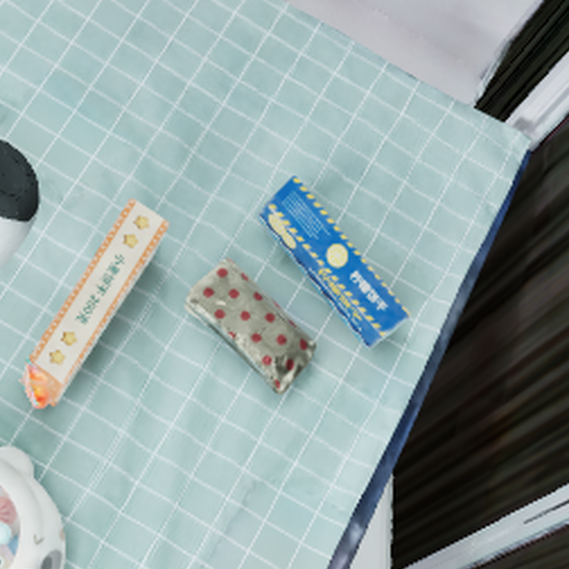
Any idea how wide the red-dotted package is (metres)? Just the number.
Answer:
0.07
Estimate the blue long box at pixel column 294, row 211's real width, not how big it looks in the image. [metres] Just the number.
Answer:
0.06
Whats the length of the red-dotted package
[metres] Just the number.
Answer:
0.15
I'd like the real length of the blue long box at pixel column 294, row 211, please. [metres] Just the number.
Answer:
0.21
depth of the blue long box at pixel column 294, row 211
[metres] Just the number.
Answer:
1.63
